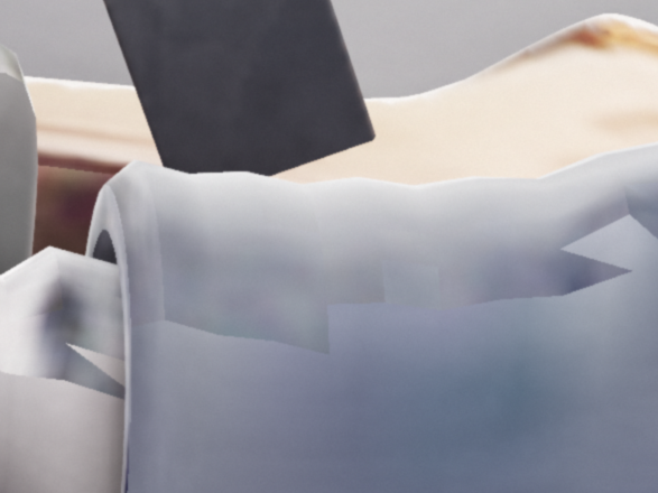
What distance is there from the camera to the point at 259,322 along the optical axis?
41.7cm

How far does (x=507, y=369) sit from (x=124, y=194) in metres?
0.04

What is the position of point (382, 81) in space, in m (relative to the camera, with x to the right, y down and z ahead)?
(0.008, -0.024, 0.602)

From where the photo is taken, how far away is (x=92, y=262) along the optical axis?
0.43 meters

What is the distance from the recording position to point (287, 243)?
1.388ft

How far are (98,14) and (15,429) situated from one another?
0.634 ft

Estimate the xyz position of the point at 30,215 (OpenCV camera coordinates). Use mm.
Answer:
(-33, -3, 466)

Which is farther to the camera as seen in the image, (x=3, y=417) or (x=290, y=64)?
(x=290, y=64)

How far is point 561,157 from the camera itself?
21.70 inches

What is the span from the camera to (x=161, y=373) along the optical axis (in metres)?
0.41

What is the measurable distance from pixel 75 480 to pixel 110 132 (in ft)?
0.39

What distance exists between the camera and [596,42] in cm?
58.1

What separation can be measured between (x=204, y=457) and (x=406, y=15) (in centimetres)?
21.9

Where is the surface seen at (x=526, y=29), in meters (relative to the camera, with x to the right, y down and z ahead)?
(0.029, -0.032, 0.627)

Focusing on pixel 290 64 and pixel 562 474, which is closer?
pixel 562 474

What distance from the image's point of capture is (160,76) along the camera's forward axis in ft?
1.64

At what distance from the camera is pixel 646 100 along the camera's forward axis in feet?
1.87

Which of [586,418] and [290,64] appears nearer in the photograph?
[586,418]

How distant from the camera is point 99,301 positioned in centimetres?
42.8

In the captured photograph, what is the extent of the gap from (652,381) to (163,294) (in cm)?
4.9
